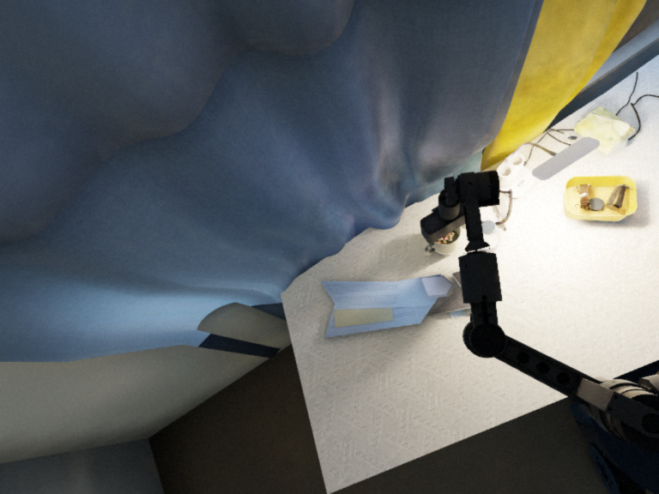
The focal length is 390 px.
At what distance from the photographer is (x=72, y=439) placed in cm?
153.3

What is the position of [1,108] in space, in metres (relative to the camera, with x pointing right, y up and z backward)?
(-0.334, 0.141, -0.396)

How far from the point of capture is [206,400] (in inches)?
79.26

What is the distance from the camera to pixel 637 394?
59.8cm

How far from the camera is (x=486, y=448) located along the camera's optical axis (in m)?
1.594

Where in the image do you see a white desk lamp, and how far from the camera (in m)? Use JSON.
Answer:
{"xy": [517, 181], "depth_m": 1.143}

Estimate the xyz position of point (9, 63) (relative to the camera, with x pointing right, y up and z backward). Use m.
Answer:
(-0.303, 0.175, -0.369)

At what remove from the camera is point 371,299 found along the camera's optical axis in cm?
114.6

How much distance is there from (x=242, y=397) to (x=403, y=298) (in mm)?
1230

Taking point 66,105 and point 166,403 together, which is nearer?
point 66,105

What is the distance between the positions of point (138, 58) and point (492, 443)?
1.781 metres

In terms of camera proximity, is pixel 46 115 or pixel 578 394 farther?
pixel 578 394

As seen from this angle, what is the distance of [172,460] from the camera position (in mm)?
1964

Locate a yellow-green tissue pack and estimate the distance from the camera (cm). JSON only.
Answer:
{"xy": [617, 132], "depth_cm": 106.6}

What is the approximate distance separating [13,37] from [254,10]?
0.224 m

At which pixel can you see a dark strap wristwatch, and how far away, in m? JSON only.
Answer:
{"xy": [610, 201], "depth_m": 1.051}

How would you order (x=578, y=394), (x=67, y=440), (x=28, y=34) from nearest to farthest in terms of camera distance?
1. (x=28, y=34)
2. (x=578, y=394)
3. (x=67, y=440)

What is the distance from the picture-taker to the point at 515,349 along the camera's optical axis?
76.6cm

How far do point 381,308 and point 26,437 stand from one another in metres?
1.280

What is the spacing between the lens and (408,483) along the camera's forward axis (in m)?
1.633

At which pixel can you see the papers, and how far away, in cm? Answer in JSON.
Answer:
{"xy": [399, 301], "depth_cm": 112.2}
